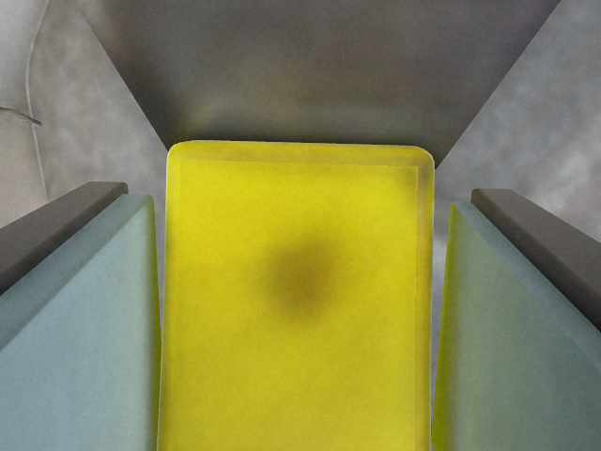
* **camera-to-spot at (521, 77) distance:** 11.1 centimetres.
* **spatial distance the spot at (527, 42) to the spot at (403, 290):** 2.7 centimetres.
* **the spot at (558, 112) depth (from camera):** 10.8 centimetres.
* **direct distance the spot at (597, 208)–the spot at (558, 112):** 2.0 centimetres.
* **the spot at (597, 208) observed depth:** 11.5 centimetres.
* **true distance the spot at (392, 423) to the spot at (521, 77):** 7.3 centimetres.
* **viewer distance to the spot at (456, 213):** 6.3 centimetres.
